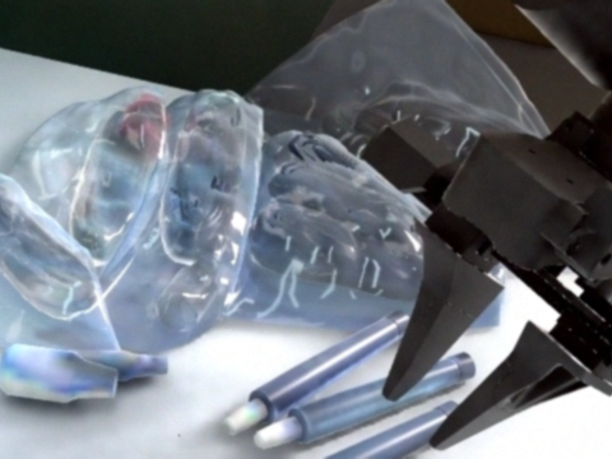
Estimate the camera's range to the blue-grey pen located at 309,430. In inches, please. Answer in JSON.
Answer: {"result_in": 21.1}
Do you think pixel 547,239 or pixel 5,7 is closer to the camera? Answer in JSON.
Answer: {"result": "pixel 547,239"}
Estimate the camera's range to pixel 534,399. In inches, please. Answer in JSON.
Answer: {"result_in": 20.2}
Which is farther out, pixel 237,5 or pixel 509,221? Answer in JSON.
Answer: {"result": "pixel 237,5"}
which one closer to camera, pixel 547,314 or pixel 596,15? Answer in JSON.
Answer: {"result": "pixel 596,15"}
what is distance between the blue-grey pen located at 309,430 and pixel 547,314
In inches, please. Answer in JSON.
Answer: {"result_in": 6.9}
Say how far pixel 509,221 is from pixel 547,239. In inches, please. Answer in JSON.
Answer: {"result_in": 0.6}
